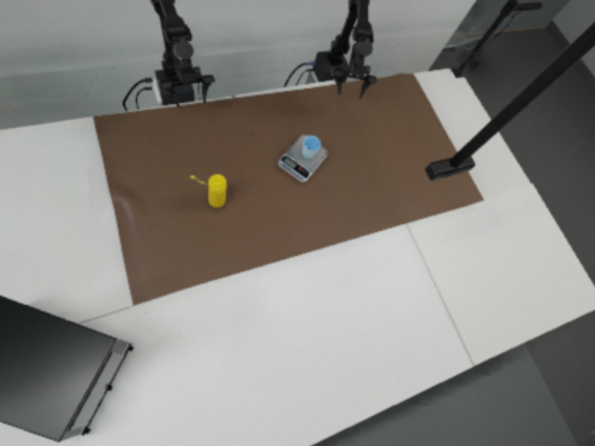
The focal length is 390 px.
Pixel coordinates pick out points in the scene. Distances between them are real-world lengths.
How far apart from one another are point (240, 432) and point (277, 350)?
27.5 cm

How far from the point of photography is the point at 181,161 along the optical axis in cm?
163.8

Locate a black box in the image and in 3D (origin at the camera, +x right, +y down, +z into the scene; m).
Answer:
[25,376], at (-0.696, 0.392, 1.072)

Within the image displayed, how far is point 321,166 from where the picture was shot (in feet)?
5.772

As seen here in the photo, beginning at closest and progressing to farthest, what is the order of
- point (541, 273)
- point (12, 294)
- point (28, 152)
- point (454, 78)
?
point (12, 294) → point (28, 152) → point (541, 273) → point (454, 78)

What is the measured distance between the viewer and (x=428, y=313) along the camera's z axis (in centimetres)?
160.0

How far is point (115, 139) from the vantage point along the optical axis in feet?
5.308

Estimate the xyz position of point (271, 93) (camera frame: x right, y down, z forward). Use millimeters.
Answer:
(-123, -627, 1861)

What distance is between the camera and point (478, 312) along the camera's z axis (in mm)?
1647

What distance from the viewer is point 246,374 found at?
4.568 ft

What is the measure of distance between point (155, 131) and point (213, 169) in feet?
0.966

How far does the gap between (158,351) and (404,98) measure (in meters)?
1.640

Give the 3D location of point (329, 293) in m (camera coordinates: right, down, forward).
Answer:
(0.128, 0.274, 1.552)

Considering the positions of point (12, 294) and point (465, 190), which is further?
point (465, 190)

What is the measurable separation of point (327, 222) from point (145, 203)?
0.727 m

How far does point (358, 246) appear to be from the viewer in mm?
1651

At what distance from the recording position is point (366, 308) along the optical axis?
155.9cm

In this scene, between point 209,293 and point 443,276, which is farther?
point 443,276
